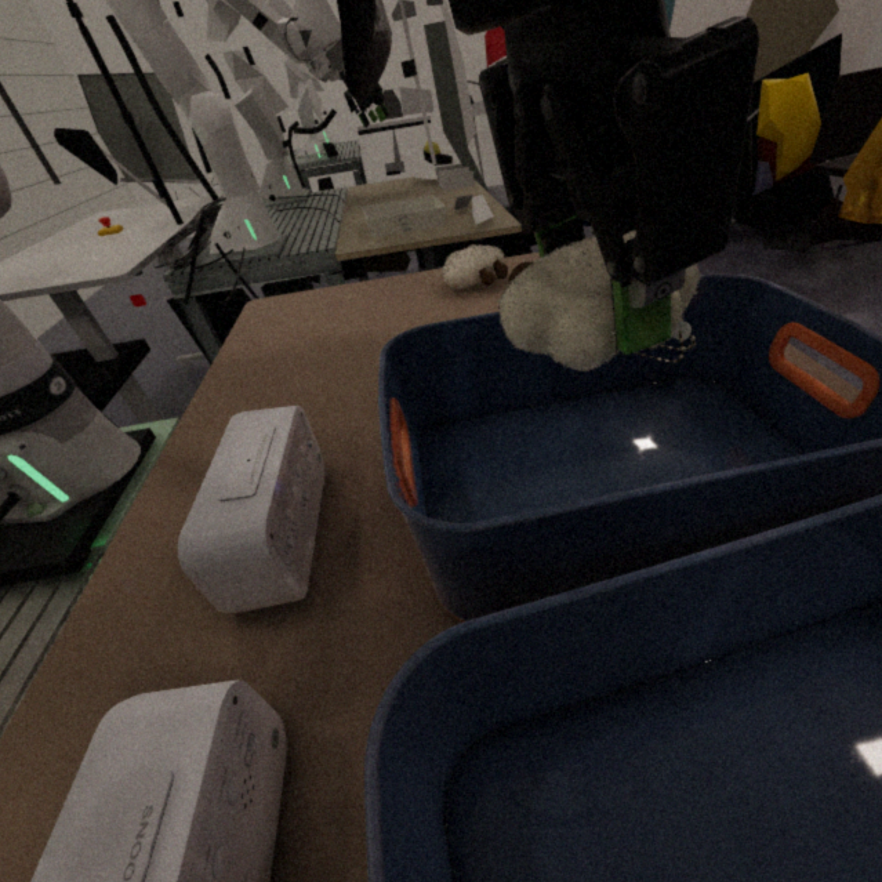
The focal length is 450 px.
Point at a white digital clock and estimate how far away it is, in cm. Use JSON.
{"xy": [164, 826], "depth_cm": 14.1}
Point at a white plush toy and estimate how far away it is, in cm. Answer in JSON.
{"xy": [579, 326], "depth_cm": 19.4}
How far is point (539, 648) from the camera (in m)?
0.168
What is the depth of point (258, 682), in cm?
24.4
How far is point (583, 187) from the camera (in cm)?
15.6
